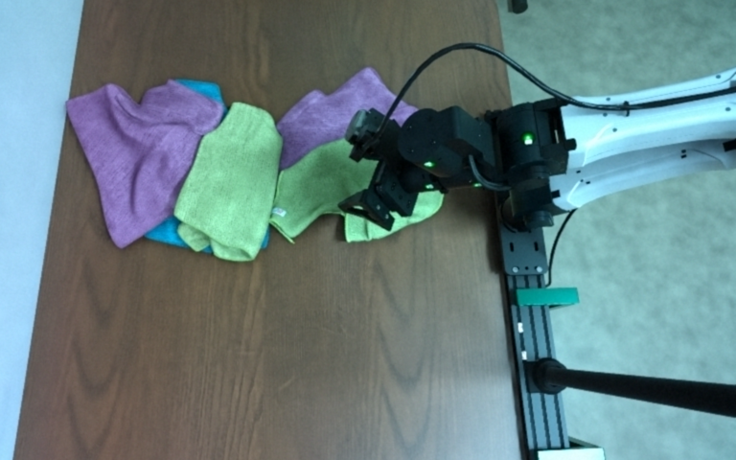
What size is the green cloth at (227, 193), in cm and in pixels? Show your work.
Actual size ≈ 25.7 cm
Edges: (211, 249), (254, 106)
Apparent size = √((254 - 211)² + (249 - 106)²) = 149 px
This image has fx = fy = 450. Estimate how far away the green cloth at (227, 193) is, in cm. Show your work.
Distance from the camera = focal length × actual size / apparent size = 450 × 25.7 / 149 = 77.6 cm
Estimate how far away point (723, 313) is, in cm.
150.0
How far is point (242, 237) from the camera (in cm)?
71.0
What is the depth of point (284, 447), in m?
0.662
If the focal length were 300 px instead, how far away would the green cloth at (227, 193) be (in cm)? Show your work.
Distance from the camera = focal length × actual size / apparent size = 300 × 25.7 / 149 = 51.7 cm
